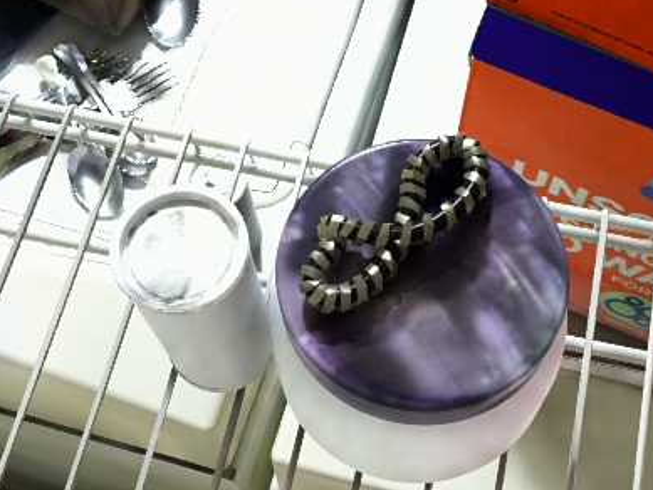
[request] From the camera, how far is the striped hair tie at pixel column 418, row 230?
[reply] 0.297 metres
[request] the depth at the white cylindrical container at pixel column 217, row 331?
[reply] 0.320 metres
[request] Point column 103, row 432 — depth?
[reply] 0.677 metres
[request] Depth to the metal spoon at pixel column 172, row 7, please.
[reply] 0.825 metres
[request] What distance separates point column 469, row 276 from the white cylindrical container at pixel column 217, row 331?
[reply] 0.082 metres
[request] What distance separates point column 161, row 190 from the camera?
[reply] 0.311 metres
